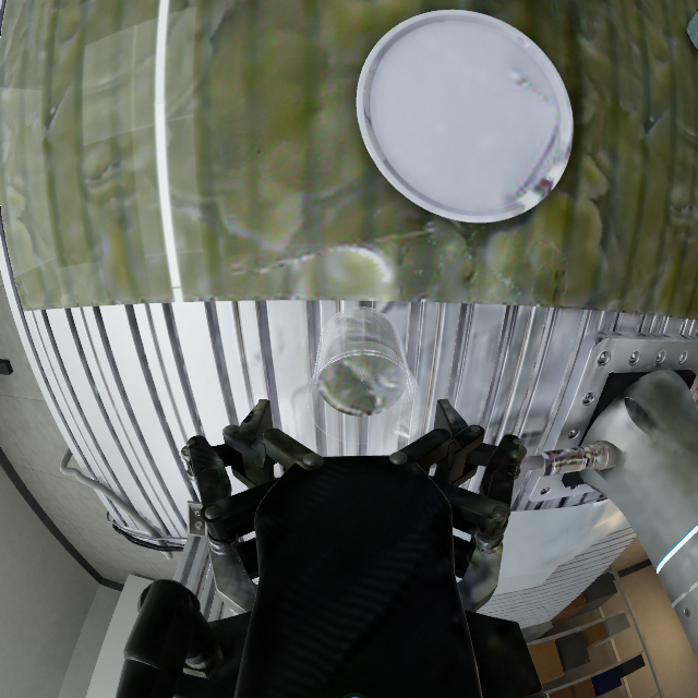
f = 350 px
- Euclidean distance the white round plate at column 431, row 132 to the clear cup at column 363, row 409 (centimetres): 19.2
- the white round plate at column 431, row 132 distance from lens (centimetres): 19.5
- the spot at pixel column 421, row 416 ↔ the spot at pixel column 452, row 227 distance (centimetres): 16.9
